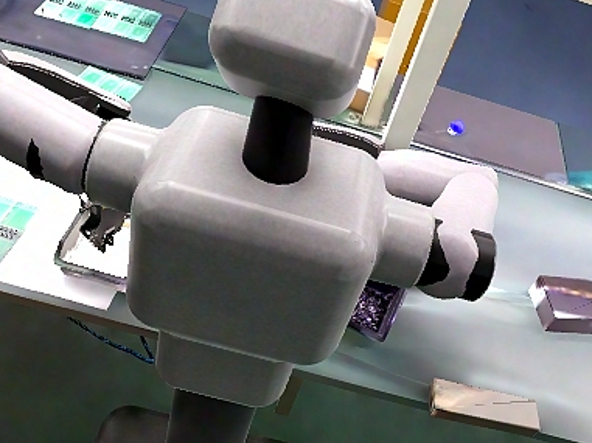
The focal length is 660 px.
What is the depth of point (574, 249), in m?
1.603
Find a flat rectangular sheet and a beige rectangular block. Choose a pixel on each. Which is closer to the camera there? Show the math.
Flat rectangular sheet: pixel (55, 6), depth ≈ 170.5 cm
Beige rectangular block: pixel (497, 408), depth ≈ 118.0 cm
Compare the depths: 118.0 < 170.5
Answer: beige rectangular block
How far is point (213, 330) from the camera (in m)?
0.744
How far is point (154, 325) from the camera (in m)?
0.753
